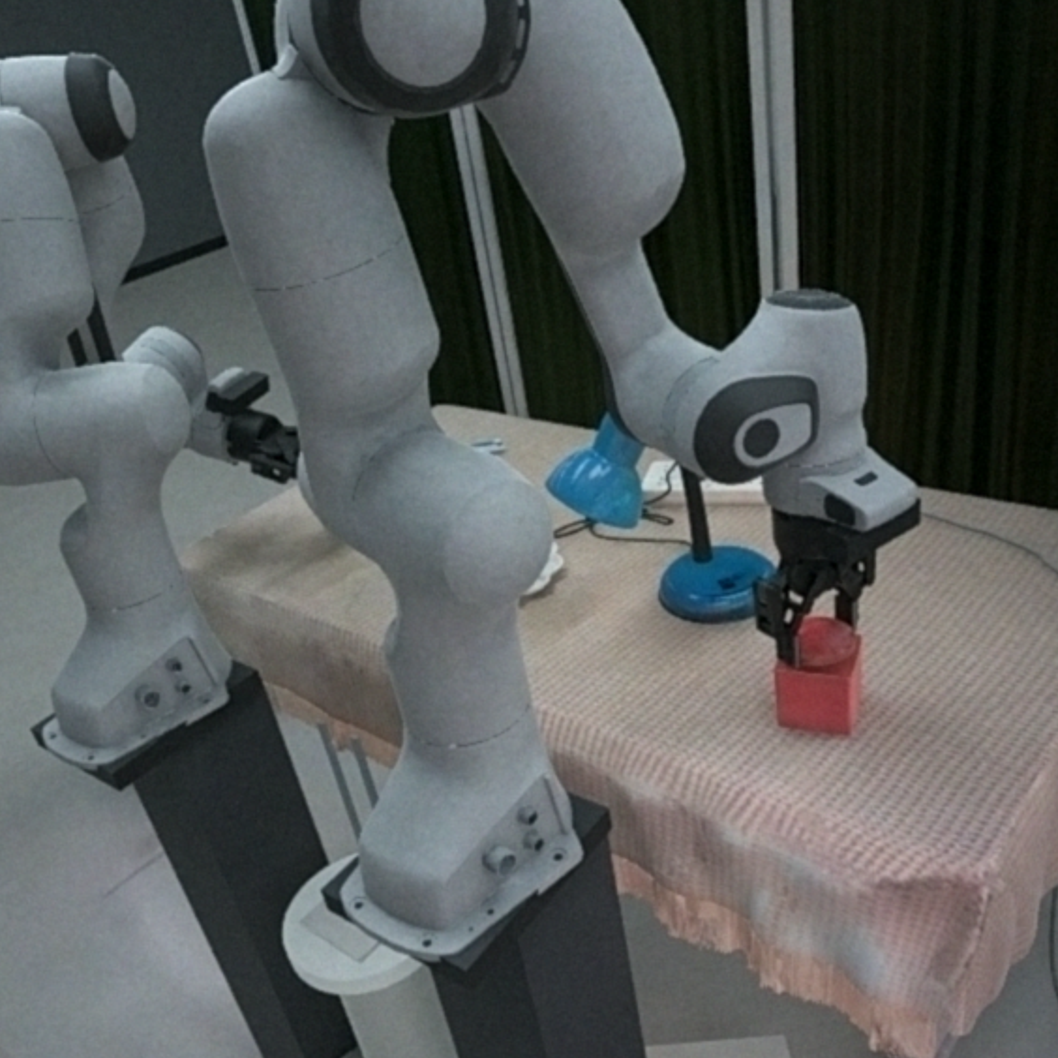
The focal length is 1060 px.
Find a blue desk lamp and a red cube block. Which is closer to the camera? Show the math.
Blue desk lamp: at (711, 578), depth ≈ 124.6 cm
Red cube block: at (815, 708), depth ≈ 101.5 cm
Comparison: 101.5 < 124.6
Closer to the camera: red cube block
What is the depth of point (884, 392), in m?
1.575
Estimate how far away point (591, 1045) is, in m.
1.060
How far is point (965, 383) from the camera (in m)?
1.507
